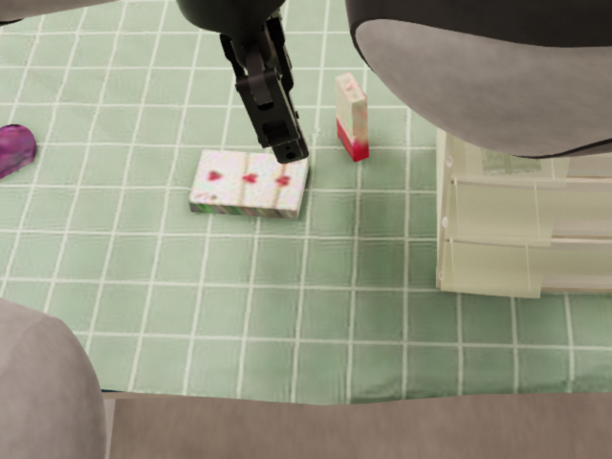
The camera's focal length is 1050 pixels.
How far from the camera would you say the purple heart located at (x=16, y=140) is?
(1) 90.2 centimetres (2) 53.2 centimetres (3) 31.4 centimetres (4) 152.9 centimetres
1

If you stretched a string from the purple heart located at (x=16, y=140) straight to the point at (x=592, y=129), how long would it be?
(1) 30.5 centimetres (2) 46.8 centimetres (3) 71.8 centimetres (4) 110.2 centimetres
3

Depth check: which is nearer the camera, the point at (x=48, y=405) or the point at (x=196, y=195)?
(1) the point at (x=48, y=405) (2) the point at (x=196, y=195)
1

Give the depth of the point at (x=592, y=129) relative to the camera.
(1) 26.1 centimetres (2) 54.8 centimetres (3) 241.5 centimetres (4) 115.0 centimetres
1

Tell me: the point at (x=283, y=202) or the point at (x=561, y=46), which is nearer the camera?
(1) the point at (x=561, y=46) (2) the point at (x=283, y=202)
1

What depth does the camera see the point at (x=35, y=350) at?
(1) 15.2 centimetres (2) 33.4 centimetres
2

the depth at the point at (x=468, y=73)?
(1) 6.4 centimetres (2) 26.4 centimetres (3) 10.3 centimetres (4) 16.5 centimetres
2

